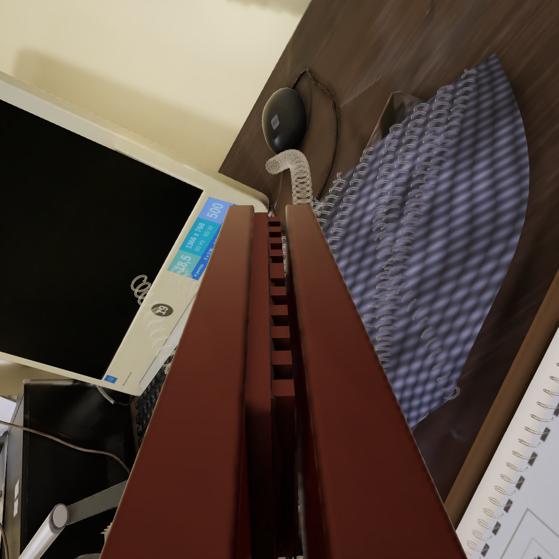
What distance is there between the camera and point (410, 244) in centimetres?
29.0

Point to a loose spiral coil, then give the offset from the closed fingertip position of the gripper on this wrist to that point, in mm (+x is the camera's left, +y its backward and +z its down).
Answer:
(281, 159), offset (-3, -334, -99)

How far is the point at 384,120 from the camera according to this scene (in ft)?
1.276

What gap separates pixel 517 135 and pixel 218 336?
11.40 inches

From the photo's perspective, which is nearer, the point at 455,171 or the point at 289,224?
the point at 289,224

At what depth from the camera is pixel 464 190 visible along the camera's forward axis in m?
0.285

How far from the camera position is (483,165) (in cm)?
28.5

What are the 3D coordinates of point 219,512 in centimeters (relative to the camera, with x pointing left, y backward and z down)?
(0.3, -2.8, 1.3)

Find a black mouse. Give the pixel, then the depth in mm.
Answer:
(277, 130), 521 mm

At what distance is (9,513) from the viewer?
782mm

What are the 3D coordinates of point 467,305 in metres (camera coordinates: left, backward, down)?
(-0.100, -0.263, 0.014)

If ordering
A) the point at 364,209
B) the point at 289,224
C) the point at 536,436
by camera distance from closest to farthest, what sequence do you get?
the point at 289,224 → the point at 536,436 → the point at 364,209

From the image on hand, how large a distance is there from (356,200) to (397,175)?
0.097 ft

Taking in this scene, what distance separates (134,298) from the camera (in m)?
0.651

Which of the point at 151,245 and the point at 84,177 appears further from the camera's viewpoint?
the point at 151,245

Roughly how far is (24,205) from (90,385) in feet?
1.423

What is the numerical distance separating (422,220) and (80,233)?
0.423 m

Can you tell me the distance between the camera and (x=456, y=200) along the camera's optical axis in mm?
286

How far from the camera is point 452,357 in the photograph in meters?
0.261
